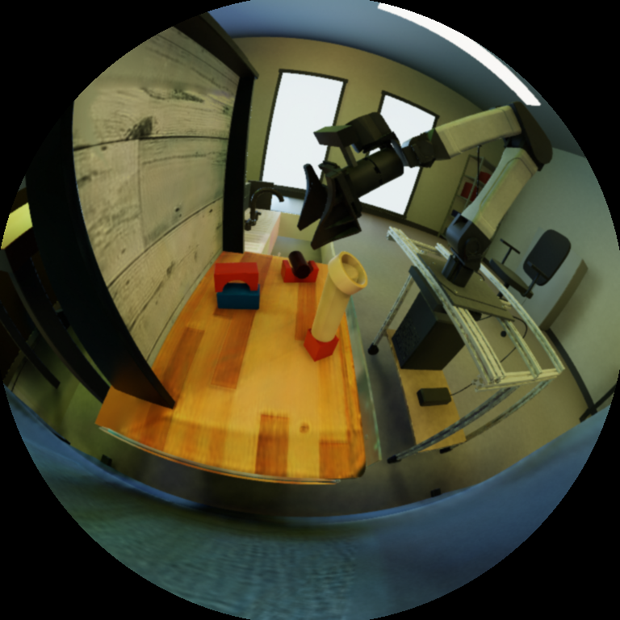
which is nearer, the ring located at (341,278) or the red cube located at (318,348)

The ring is nearer the lens.

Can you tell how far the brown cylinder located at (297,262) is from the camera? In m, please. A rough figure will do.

It's about 0.37m away.

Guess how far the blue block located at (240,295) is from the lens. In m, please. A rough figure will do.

0.29m.

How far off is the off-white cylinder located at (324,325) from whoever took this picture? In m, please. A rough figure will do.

Maybe 0.23m.

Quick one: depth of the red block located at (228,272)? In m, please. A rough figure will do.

0.27m.

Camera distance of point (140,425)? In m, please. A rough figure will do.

I'd estimate 0.15m.

